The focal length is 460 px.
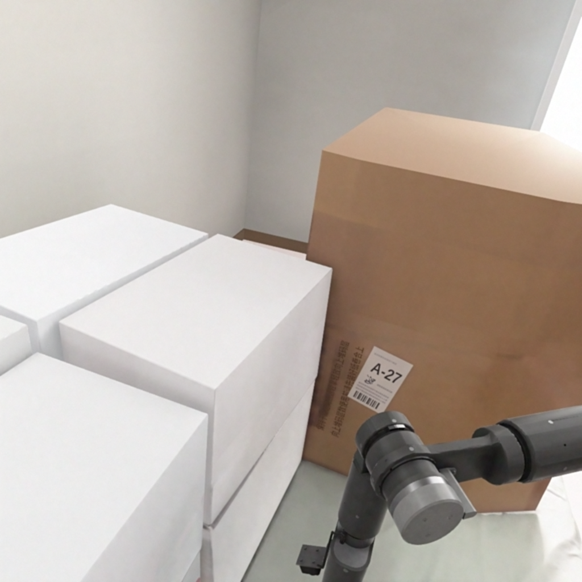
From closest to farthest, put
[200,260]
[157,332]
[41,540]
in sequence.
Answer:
[41,540] < [157,332] < [200,260]

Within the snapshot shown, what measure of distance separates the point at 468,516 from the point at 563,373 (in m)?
0.467

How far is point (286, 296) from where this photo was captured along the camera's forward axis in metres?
0.655

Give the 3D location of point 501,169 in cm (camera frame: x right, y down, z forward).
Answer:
(33.9, -19.5, 74.2)

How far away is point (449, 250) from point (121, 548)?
550 millimetres

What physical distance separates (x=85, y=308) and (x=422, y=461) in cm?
42.9

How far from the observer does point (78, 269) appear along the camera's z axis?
64.0 cm

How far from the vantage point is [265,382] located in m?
0.606

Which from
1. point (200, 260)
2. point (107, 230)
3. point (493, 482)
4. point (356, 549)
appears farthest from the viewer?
point (107, 230)

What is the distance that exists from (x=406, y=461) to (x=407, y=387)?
423 millimetres

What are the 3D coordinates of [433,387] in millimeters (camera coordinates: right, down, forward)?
(241, 164, 781)

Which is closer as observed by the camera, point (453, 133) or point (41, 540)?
point (41, 540)

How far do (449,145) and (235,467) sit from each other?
2.323 ft

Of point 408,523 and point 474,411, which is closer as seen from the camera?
point 408,523

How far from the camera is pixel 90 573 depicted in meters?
0.331

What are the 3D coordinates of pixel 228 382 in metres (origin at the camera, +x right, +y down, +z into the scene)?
(-0.067, 0.099, 0.499)

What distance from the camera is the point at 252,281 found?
2.237 ft

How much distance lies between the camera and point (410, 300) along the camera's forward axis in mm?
732

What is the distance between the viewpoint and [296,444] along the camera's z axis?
86.6 cm

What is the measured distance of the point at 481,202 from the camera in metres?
0.635

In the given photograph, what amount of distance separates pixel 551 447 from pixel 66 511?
0.420 metres

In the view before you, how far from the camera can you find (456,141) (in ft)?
3.156

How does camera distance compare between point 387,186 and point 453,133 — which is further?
point 453,133
